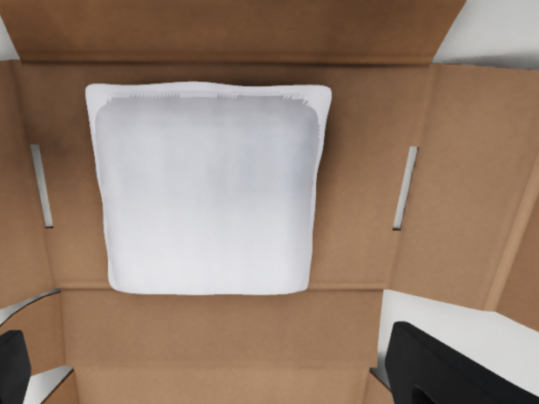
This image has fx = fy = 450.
[request] What is the full left/right, up/down, forward/back move of the jaws toward the spot at pixel 204,212? Use a full sentence.
[reply] I'd say 0.2 cm to the left, 0.7 cm up and 5.8 cm forward.
[request] What is the full left/right, up/down, forward/back move of the jaws toward the spot at pixel 63,115? Use a full sentence.
[reply] I'd say 5.4 cm to the left, 3.5 cm up and 8.2 cm forward.
[request] Along the approach axis, how far is the spot at pixel 461,340 ahead of the jaws? Tell me briefly.
[reply] That'd be 8.5 cm.
[request] I'm aiming for the spot at pixel 461,340: left or right from here? Tell me briefly.
[reply] Pretty sure it's right.
